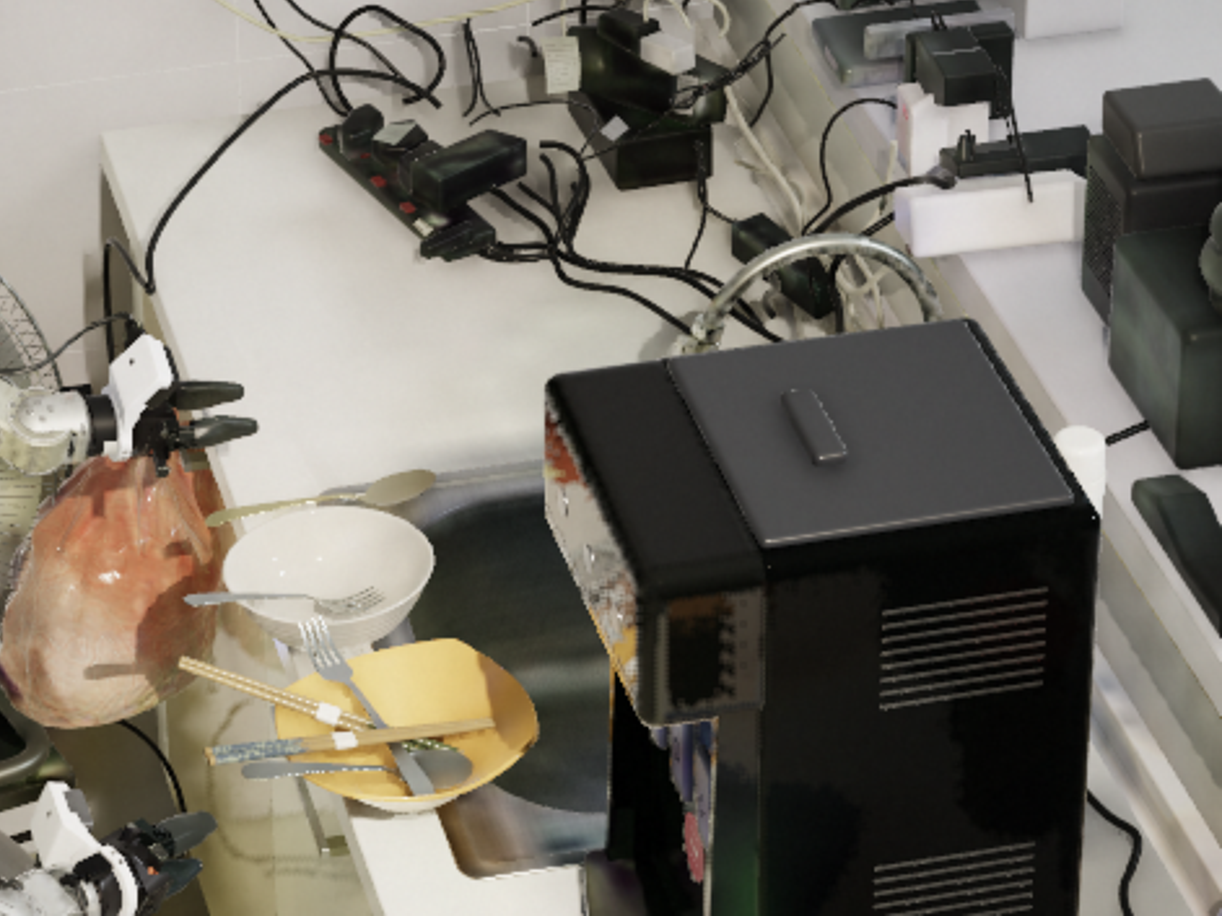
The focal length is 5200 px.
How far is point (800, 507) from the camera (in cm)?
349.8
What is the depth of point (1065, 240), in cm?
421.1
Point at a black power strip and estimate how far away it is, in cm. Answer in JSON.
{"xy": [367, 156], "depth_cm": 483.5}
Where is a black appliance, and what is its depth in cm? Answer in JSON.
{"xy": [761, 800], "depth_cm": 355.5}
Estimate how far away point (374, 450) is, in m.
4.45
